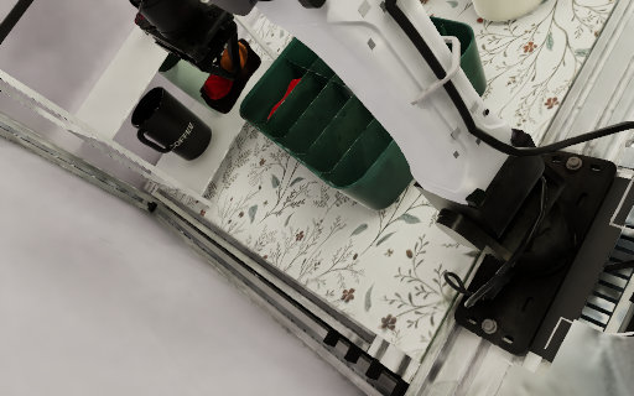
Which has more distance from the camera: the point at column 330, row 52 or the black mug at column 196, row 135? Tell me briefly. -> The black mug at column 196, row 135 lies farther out.
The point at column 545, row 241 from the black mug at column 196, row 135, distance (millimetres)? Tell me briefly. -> Straight line: 584 millimetres.
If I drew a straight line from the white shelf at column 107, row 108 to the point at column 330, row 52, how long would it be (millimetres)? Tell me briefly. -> I get 550 millimetres.
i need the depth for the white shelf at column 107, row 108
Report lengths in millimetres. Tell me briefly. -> 671 millimetres or so.
